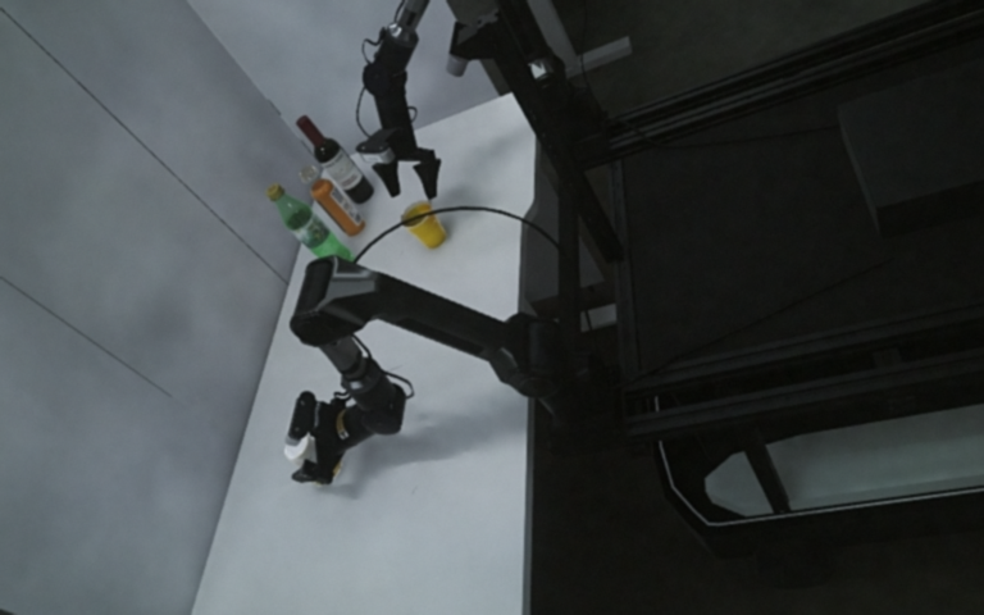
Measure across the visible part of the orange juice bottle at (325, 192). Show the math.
Actual size ≈ 18.5 cm
Edges: (303, 167), (359, 231)
Size in pixels = √((359 − 303)² + (231 − 167)²) = 85 px
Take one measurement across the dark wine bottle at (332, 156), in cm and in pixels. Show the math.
Actual size ≈ 22.0 cm
Edges: (306, 126), (368, 199)
Size in pixels = √((368 − 306)² + (199 − 126)²) = 96 px
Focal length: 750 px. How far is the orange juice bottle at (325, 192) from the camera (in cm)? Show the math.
Distance = focal length × actual size ÷ size in pixels = 750 × 18.5 ÷ 85 = 163.2 cm
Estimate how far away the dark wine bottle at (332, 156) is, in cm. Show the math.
Distance = focal length × actual size ÷ size in pixels = 750 × 22.0 ÷ 96 = 171.9 cm
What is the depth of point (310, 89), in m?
1.759
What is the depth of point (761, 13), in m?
2.694
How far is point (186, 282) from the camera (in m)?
1.403
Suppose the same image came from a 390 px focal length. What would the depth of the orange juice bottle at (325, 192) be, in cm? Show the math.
Distance = focal length × actual size ÷ size in pixels = 390 × 18.5 ÷ 85 = 84.9 cm
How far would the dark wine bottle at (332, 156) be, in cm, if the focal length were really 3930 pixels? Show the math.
Distance = focal length × actual size ÷ size in pixels = 3930 × 22.0 ÷ 96 = 900.6 cm
